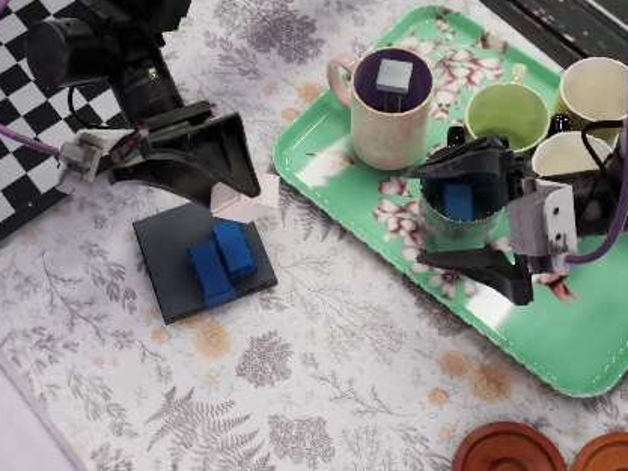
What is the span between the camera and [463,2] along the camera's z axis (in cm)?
112.8

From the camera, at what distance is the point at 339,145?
1.038 metres

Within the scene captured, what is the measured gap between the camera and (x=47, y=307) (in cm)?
97.0

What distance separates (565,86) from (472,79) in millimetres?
129

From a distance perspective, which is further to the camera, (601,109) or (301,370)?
(601,109)

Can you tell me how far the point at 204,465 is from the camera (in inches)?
34.95

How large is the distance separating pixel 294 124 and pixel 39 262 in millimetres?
327

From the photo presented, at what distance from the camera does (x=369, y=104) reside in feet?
3.379

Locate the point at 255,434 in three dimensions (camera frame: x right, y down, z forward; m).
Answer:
(-0.059, 0.200, 0.900)

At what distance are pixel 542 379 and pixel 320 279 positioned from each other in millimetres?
251

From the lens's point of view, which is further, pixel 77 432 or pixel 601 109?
pixel 601 109

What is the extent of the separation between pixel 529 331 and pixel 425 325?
0.105 meters

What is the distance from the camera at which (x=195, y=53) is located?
111.3 centimetres

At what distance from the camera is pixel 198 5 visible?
1146 millimetres

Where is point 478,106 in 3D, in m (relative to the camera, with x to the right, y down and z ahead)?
(0.177, -0.139, 0.980)

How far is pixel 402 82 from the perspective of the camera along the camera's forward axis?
921mm
